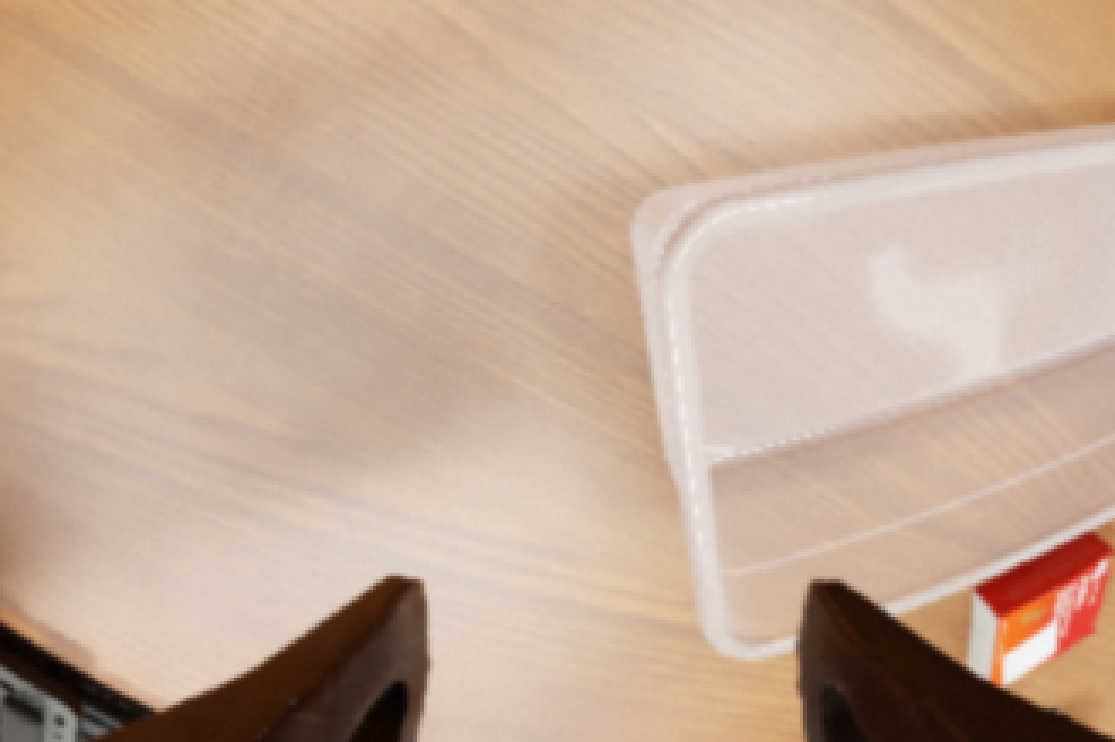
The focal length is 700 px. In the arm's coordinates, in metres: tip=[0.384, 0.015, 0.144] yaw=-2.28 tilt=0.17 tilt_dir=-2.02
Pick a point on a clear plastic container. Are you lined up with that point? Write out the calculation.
Clear plastic container: at (1103, 303)
Spot straight below the gripper: (534, 306)
Error right in the image ≈ 0.274 m
Error up in the image ≈ -0.010 m
Image right, in the arm's axes = (cos(yaw), sin(yaw)) = (cos(-2.28), sin(-2.28)) = (-0.651, -0.759)
Image up, in the arm's axes = (-sin(yaw), cos(yaw)) = (0.759, -0.651)
Move = error right × image right + error up × image up = 0.274 × (-0.651, -0.759) + (-0.010) × (0.759, -0.651) = (-0.186, -0.201) m
Target = tip + move = (0.384, 0.015) + (-0.186, -0.201) = (0.198, -0.186) m
Length of the move = √((-0.186)² + (-0.201)²) = 0.274 m
Lined up (within 0.02 m)? 0.274 ≥ 0.02, so no
